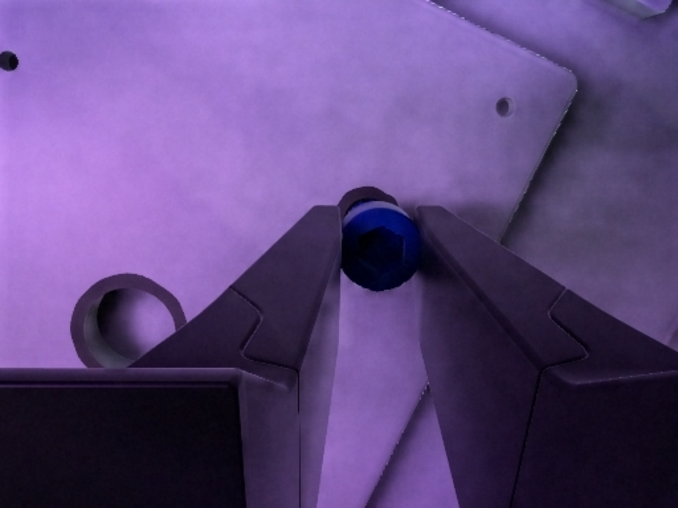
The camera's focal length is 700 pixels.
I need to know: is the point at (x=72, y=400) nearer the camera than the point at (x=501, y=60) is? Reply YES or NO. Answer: YES
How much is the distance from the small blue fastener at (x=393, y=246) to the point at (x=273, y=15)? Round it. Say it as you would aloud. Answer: five centimetres
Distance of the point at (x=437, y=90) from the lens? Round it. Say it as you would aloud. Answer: twelve centimetres
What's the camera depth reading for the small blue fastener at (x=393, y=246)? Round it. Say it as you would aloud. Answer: eleven centimetres
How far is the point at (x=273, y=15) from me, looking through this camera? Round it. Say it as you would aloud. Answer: twelve centimetres
